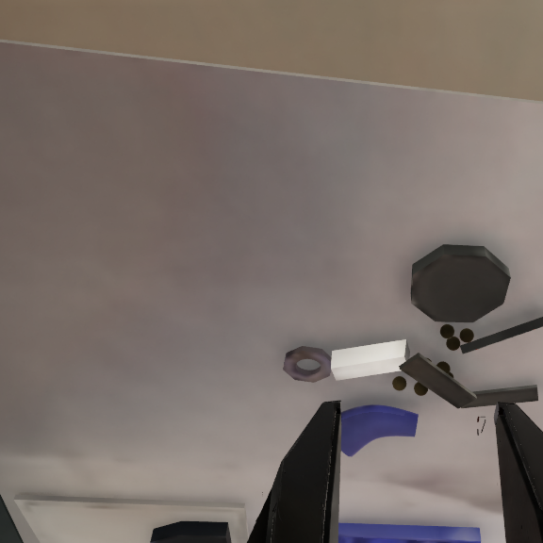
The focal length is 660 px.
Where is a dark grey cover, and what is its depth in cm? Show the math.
Location: (468, 273)
Edge pixels: (411, 283), (509, 283)
Size in pixels = 509 - 411 = 98 px
Physical size ~ 2.1 cm
Depth = focal length * physical size / size in pixels = 660 * 2.1 / 98 = 14.1 cm
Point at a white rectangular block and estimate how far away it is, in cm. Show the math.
Location: (371, 355)
Edge pixels: (330, 366), (409, 354)
Size in pixels = sqrt((409 - 330)**2 + (366 - 354)**2) = 80 px
Physical size ~ 1.9 cm
Depth = focal length * physical size / size in pixels = 660 * 1.9 / 80 = 15.7 cm
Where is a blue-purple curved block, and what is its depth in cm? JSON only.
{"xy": [357, 427], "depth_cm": 17.1}
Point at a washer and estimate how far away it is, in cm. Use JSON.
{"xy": [296, 354], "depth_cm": 16.0}
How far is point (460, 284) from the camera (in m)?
0.142
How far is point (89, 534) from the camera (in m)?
0.227
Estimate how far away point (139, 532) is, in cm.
22.5
